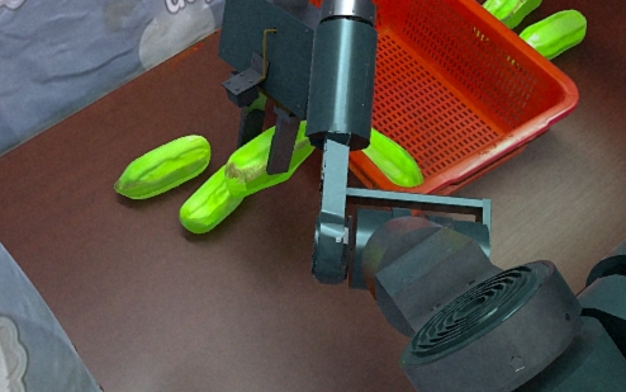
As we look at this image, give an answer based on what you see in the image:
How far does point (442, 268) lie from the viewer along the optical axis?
424 mm

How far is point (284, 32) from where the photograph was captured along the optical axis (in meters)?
0.831

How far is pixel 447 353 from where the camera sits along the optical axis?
339 millimetres

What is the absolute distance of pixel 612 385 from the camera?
0.339 m

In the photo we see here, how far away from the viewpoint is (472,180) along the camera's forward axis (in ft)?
3.511

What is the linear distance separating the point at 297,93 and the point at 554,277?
509mm

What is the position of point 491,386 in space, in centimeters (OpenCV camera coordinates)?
(6.5, 7.0, 33.4)

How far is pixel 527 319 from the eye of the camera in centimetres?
33.3

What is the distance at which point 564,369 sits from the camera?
0.340 metres

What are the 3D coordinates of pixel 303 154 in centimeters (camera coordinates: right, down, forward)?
(-1.0, -4.3, 93.3)

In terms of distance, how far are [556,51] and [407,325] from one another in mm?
741

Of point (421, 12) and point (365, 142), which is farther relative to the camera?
point (421, 12)

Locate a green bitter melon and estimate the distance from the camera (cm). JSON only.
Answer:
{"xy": [143, 171], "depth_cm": 103.8}

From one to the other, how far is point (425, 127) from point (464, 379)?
79.5 cm

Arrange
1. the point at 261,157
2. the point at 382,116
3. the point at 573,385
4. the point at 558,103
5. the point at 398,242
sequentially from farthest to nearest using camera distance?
the point at 382,116 → the point at 558,103 → the point at 261,157 → the point at 398,242 → the point at 573,385

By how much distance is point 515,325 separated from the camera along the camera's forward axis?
33.2cm

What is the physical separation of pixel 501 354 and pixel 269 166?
1.931 ft

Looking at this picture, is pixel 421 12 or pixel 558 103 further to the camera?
pixel 421 12
